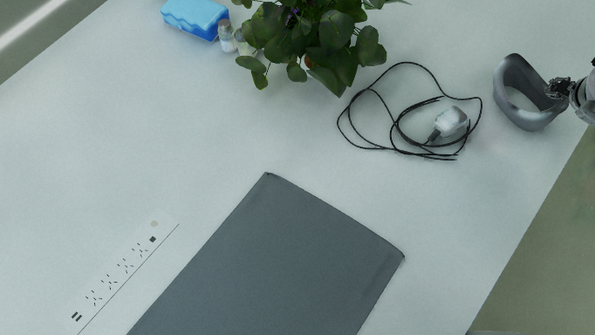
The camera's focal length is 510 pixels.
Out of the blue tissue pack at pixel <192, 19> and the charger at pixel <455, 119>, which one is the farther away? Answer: The blue tissue pack.
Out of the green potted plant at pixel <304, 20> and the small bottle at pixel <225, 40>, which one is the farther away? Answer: The small bottle.
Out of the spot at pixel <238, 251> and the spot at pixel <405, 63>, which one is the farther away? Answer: The spot at pixel <405, 63>.
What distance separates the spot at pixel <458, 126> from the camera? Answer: 1099 mm.
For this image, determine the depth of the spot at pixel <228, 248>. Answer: 1012 mm.
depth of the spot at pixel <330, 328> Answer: 925 mm.
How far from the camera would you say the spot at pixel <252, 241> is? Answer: 1018 mm.
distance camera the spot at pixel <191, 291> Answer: 970 mm.
